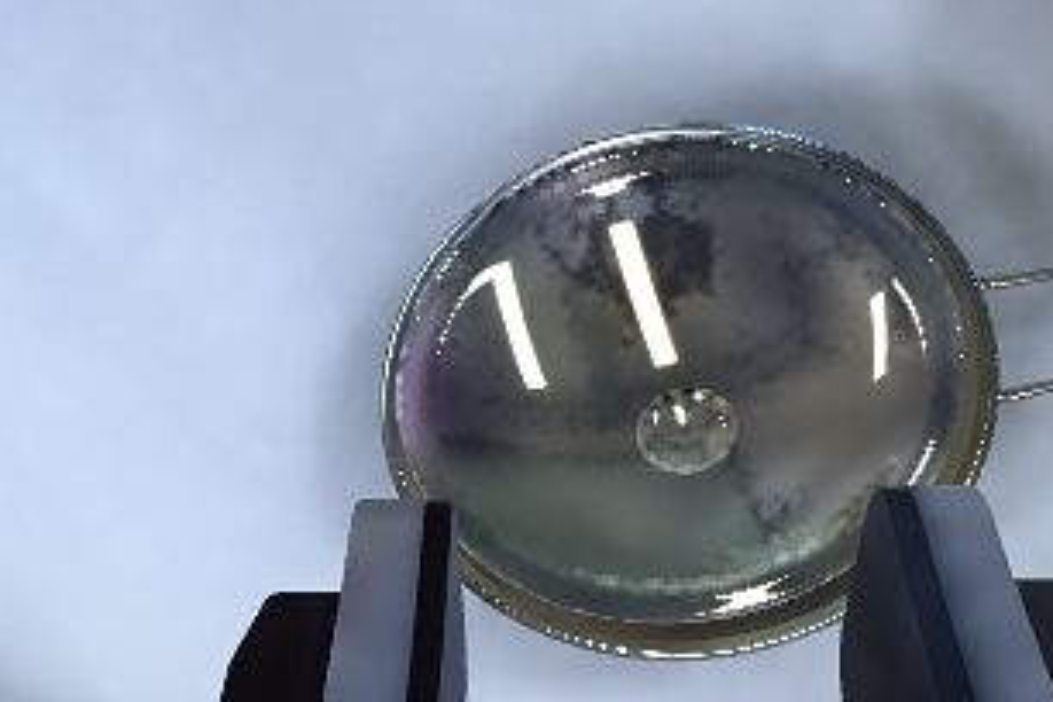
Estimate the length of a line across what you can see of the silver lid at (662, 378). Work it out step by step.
Physical size: about 9.1 cm
Edges: (396, 378), (966, 378)
Size in the image = 966 - 396 = 570 px
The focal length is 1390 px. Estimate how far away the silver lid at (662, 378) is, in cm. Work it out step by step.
Distance from the camera = focal length * physical size / size in the image = 1390 * 9.1 / 570 = 22.2 cm
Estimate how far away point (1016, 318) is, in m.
0.247
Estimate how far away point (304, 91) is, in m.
0.229
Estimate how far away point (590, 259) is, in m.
0.207
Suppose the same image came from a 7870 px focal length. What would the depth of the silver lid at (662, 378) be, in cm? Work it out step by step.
Distance from the camera = focal length * physical size / size in the image = 7870 * 9.1 / 570 = 125.6 cm
